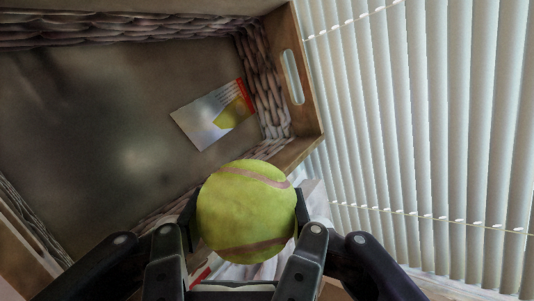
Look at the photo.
Relative to the gripper, the flat rectangular card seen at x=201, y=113 is on the left.
The forward offset of the flat rectangular card from the gripper's fingertips along the approach axis is 14.7 centimeters.
On the wrist cam picture, the flat rectangular card is away from where the fingers aim, vertically, by 3.2 centimeters up.
